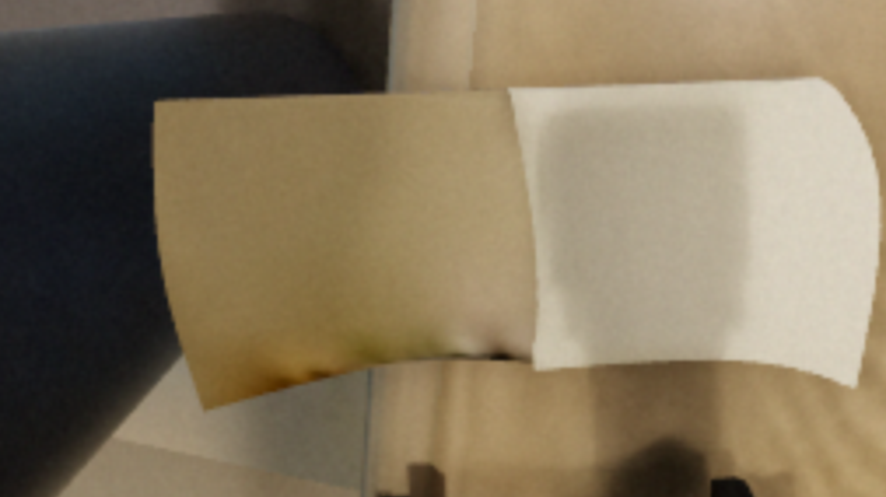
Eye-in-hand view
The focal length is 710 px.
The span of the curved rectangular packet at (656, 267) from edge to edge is 3 in.
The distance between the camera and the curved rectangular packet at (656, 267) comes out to 7 in.
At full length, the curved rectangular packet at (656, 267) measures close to 7 in.
